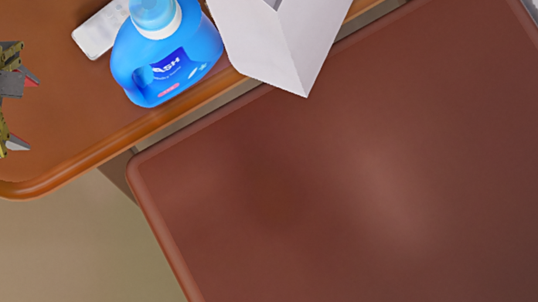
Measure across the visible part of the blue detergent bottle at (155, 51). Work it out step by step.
Real size ≈ 14.7 cm
Opposite edges: (115, 79), (208, 17)
Size in the image = √((208 − 115)² + (79 − 17)²) = 112 px
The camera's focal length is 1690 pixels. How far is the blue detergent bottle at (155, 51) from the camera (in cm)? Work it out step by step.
Depth = focal length × real size ÷ size in the image = 1690 × 14.7 ÷ 112 = 221.8 cm
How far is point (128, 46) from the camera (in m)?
2.195
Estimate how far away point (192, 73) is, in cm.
231.9
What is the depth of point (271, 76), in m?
2.328
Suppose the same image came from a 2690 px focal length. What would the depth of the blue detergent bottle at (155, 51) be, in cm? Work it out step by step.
Depth = focal length × real size ÷ size in the image = 2690 × 14.7 ÷ 112 = 353.1 cm
